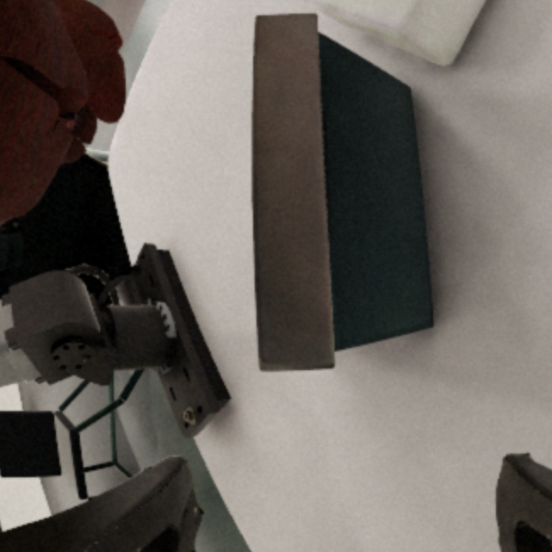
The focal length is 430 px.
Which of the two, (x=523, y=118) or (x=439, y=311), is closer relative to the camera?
(x=523, y=118)

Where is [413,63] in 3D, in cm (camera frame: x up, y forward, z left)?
(13.0, 23.3, -8.4)

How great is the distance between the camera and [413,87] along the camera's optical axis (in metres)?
0.23

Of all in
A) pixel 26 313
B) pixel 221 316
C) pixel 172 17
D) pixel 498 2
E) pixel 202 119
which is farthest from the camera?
pixel 172 17

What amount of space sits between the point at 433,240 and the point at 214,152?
0.816 ft

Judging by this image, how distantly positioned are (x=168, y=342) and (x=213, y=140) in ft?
0.65

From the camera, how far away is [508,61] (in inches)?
7.31

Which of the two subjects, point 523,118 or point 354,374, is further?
point 354,374

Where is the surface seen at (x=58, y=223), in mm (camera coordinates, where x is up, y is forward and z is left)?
(90, 828, 458)

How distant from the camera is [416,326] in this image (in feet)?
0.71

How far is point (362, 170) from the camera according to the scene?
0.19 m

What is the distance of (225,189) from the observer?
15.21 inches

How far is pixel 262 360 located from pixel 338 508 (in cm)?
19.3

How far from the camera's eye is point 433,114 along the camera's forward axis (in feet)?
0.74

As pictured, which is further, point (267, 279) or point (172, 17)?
point (172, 17)

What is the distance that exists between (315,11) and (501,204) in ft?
0.73

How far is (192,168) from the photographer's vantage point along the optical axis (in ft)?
1.43

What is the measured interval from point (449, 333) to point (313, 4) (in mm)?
217

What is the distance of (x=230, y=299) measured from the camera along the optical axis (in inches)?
14.91

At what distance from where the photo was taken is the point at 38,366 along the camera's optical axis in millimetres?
320

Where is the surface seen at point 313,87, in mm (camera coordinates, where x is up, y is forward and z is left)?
(77, 165, -14)

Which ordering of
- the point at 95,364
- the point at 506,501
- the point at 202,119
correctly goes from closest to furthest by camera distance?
the point at 506,501
the point at 95,364
the point at 202,119

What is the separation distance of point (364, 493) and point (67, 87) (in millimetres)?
284
